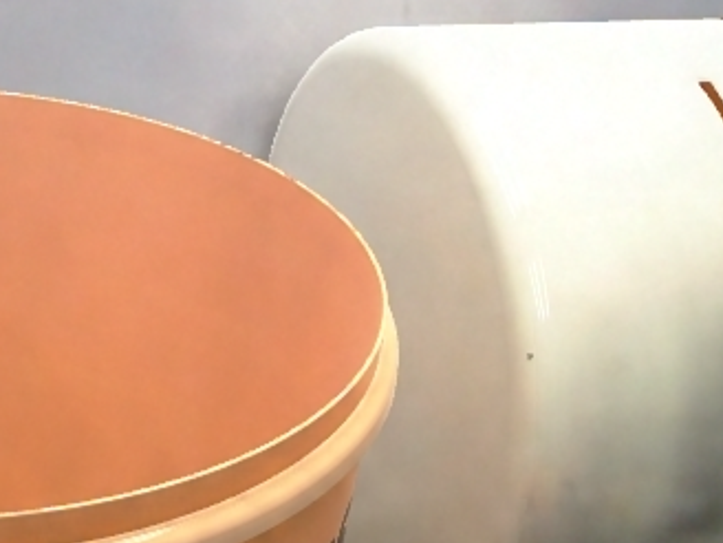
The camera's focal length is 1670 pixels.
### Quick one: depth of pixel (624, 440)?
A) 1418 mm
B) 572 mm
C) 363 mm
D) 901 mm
B

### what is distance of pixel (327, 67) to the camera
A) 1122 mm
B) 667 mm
B

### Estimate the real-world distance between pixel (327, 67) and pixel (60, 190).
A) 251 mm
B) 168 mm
B

